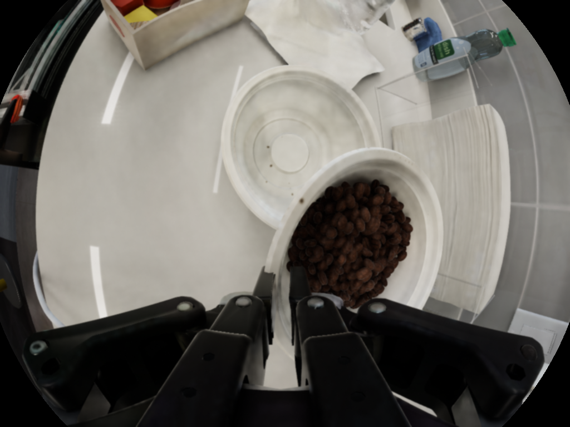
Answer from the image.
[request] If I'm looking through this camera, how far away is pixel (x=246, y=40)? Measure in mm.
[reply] 185 millimetres
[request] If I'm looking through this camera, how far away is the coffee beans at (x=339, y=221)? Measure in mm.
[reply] 126 millimetres
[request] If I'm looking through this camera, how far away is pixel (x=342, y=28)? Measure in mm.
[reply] 224 millimetres
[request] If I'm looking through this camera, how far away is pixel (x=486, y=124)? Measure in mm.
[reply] 131 millimetres
